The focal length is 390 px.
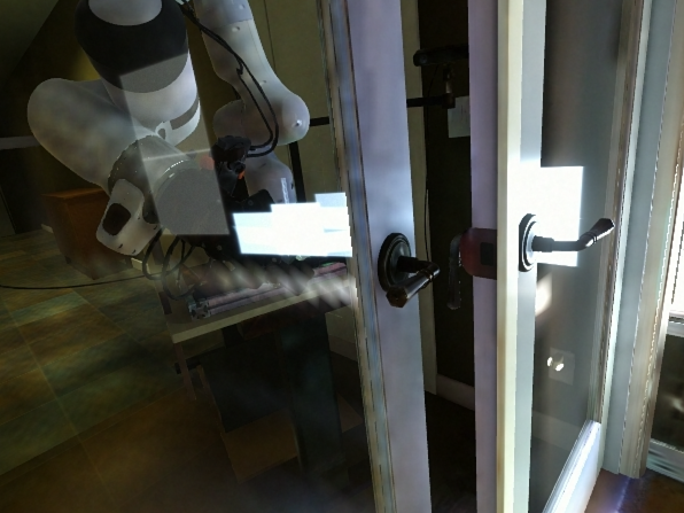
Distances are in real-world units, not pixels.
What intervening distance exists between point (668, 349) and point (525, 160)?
0.985m

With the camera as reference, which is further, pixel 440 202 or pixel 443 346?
pixel 443 346

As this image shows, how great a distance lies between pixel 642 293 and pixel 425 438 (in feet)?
2.563

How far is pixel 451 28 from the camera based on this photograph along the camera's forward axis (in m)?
1.162

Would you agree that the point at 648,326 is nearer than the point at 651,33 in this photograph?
No

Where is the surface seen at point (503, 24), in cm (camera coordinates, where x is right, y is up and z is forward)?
(13.9, 19.9, 33.8)

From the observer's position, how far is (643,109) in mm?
877

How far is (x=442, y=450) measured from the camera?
1.355m

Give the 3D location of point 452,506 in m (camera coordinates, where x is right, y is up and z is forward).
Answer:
(0.328, -0.738, 1.155)

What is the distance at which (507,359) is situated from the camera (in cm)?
44.3

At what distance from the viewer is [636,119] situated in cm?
86.0

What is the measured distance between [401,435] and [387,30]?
46.5 centimetres

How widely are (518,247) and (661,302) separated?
0.825 meters

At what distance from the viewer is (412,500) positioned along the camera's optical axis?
54.7cm

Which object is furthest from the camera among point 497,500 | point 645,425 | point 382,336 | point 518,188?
point 645,425

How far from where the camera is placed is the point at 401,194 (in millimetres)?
440

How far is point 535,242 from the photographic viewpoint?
44.3 centimetres
